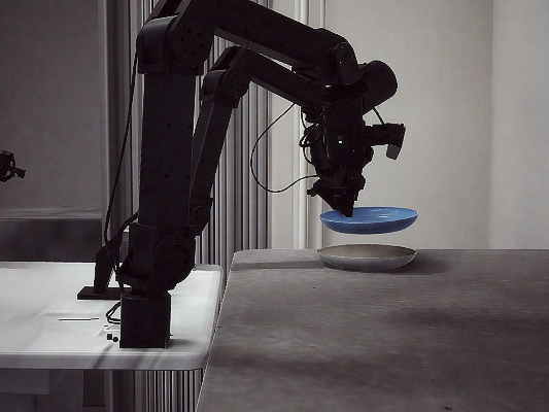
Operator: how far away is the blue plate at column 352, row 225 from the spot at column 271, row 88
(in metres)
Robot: Roughly 0.35 m.
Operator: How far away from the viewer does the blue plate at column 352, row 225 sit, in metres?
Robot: Somewhere near 1.58 m.
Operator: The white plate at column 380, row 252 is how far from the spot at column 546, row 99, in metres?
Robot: Just about 0.64 m.
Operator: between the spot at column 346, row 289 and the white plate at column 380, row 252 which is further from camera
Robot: It would be the white plate at column 380, row 252.
